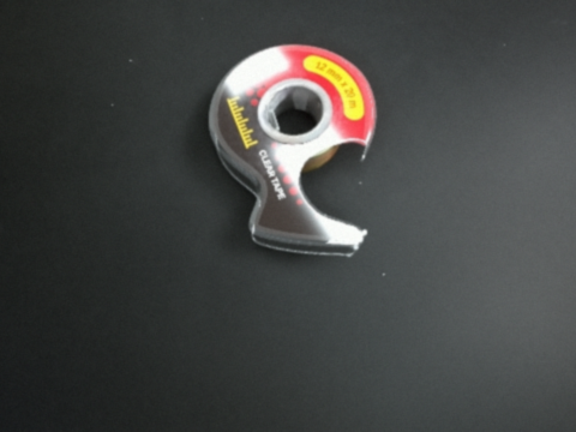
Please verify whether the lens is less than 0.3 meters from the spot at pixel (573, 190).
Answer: Yes.
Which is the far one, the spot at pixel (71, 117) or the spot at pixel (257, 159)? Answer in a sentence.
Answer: Seen from the camera, of the spot at pixel (71, 117) and the spot at pixel (257, 159) the further one is the spot at pixel (71, 117).
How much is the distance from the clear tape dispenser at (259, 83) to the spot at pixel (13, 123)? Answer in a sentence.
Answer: The clear tape dispenser at (259, 83) and the spot at pixel (13, 123) are 0.125 meters apart.
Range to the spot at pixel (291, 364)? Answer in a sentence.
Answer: Along the camera's viewing axis, the spot at pixel (291, 364) is 0.145 meters out.
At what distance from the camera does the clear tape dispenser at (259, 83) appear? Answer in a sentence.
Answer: Seen from the camera, the clear tape dispenser at (259, 83) lies at a depth of 0.162 meters.
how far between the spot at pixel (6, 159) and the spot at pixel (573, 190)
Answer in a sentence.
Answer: The straight-line distance between the spot at pixel (6, 159) and the spot at pixel (573, 190) is 0.247 meters.
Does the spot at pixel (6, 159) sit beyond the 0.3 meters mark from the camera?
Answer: No.
